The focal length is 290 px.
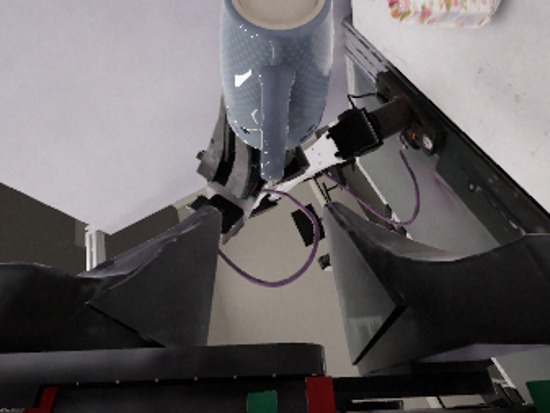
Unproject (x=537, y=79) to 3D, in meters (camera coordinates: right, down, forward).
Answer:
(0.281, -0.135, 0.314)

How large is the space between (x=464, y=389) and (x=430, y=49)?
1.704 ft

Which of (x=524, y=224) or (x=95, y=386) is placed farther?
(x=524, y=224)

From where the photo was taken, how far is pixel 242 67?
14.2 cm

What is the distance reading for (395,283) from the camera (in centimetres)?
7.6

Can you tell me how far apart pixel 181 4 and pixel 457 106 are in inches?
20.90

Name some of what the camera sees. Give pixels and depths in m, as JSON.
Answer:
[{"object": "small grey blue cup", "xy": [255, 23], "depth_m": 0.123}]

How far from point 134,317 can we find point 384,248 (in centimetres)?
6.8

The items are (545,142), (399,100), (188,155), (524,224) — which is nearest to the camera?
(545,142)

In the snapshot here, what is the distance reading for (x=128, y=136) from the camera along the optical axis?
75.4 cm

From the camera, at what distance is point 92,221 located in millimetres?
947

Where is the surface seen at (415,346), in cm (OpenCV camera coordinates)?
(3.3, 3.4, 6.8)

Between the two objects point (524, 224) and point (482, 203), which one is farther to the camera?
point (482, 203)

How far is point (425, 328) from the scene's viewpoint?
0.208 ft

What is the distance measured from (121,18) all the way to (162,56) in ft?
0.307

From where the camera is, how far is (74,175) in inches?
31.09

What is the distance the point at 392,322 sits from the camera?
7.9cm

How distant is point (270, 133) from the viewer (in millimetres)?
145
